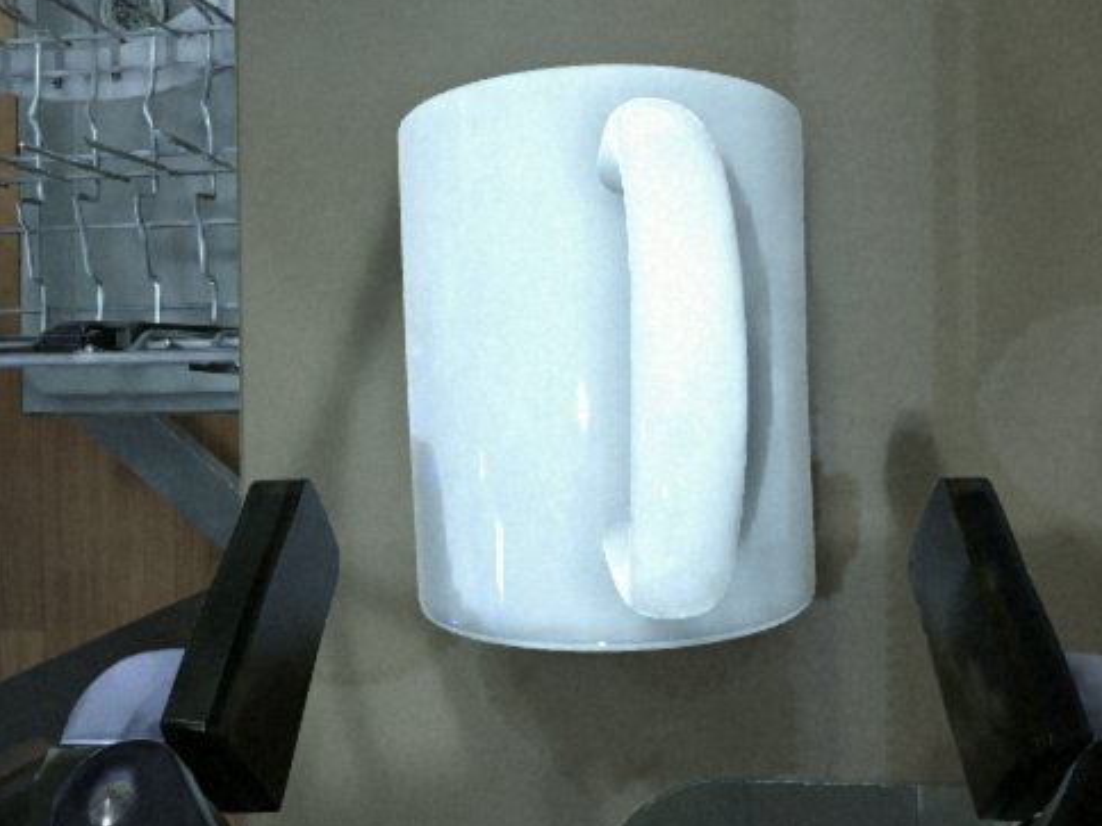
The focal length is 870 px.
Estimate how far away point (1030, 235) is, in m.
0.213
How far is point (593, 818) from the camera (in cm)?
22.4
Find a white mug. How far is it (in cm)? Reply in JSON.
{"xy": [590, 515], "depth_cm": 14.1}
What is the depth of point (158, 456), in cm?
109.5
